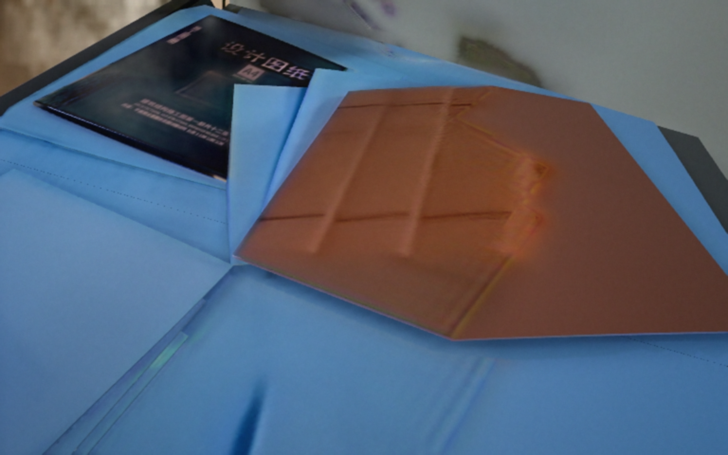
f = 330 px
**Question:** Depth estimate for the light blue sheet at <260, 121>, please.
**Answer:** Around 0.40 meters.

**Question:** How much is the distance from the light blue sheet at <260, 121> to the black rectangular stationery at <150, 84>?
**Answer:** Around 0.15 meters.

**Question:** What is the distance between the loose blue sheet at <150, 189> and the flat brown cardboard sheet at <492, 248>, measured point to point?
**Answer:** Around 0.34 meters.

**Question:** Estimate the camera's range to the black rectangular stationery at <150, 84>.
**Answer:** Around 0.42 meters.

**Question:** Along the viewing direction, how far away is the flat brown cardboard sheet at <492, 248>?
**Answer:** Around 0.33 meters.

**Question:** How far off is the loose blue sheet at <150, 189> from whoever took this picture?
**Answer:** Around 0.33 meters.

